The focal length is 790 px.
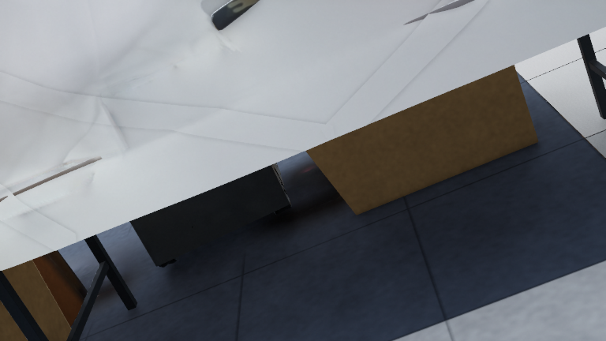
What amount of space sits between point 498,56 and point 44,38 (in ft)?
3.076

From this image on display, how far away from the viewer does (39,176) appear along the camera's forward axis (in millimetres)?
1731

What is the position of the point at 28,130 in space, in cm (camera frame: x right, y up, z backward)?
(-59.9, 8.7, -171.5)

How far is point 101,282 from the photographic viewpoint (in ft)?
7.859

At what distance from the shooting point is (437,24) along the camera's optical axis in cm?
158.8

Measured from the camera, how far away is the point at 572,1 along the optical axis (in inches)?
61.19

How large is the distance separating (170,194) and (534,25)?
83.1cm

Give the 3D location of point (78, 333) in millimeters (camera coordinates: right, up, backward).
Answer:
(-609, -442, -2138)

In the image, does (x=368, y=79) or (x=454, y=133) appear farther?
(x=454, y=133)

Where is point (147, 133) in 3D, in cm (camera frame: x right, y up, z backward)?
(-33.2, 8.0, -168.1)

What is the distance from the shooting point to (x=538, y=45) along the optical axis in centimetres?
157.9

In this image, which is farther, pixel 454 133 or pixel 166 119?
pixel 454 133

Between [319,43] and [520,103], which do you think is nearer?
[319,43]

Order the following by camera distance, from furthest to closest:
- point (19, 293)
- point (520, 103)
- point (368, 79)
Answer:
point (520, 103) → point (19, 293) → point (368, 79)

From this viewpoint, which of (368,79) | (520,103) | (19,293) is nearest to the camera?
(368,79)

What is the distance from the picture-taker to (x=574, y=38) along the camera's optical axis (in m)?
1.572

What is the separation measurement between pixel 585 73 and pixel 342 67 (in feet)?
4.571

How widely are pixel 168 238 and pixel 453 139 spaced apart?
975mm

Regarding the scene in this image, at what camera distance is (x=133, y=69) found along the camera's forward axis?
1.627 meters

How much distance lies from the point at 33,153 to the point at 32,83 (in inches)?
6.26

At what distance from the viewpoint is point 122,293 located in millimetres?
2535

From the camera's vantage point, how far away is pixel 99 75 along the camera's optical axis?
1630 mm

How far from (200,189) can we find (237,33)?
13.43 inches
